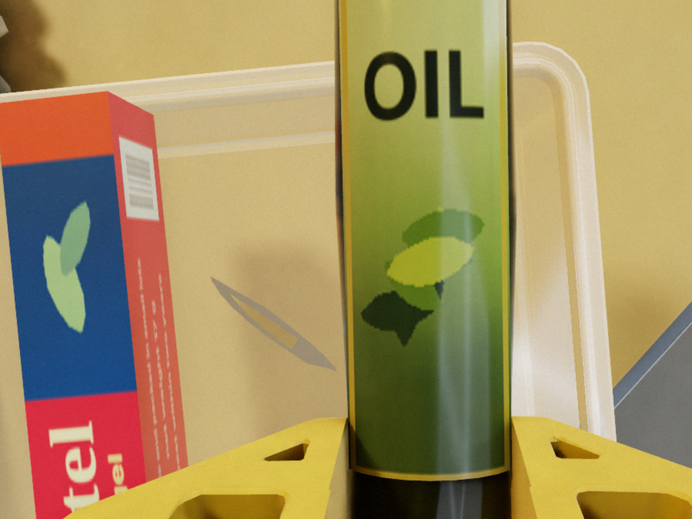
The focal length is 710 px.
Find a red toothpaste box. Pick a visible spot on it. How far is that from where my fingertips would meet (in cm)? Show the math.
Where the fingertips would meet: pixel (429, 439), depth ≈ 9.5 cm
Red toothpaste box: pixel (95, 194), depth ≈ 11.9 cm
Ahead = object depth − fingertip depth = 11.9 − 9.5 = 2.4 cm
Right of the fingertips ≈ -5.5 cm
Down from the fingertips ≈ -3.5 cm
Total distance = √(ahead² + right² + down²) = √(2.4² + (-5.5)² + (-3.5)²) = 6.9 cm
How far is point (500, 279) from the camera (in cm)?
8.7
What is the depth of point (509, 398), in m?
0.09
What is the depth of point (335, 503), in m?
0.08
